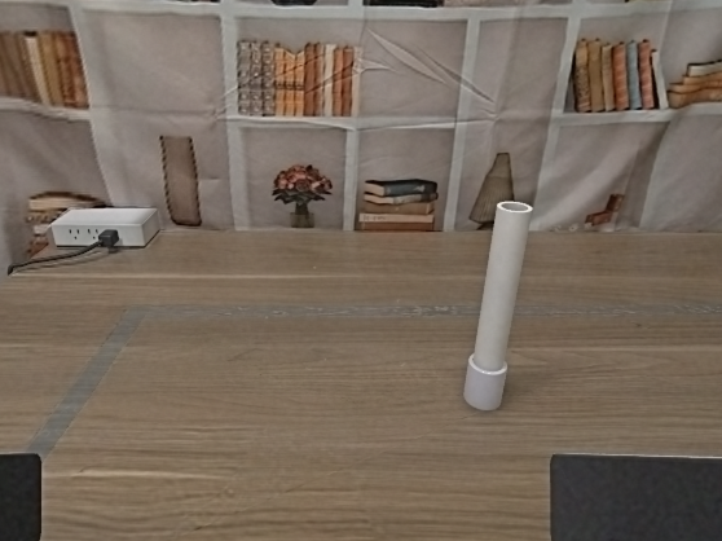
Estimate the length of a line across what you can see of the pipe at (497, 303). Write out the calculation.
Real size ≈ 19.0 cm
Opposite edges: (480, 410), (515, 202)
Size in the image = √((515 − 480)² + (410 − 202)²) = 211 px
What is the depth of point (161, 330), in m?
0.56
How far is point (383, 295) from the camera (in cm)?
63.6
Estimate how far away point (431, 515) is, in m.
0.35
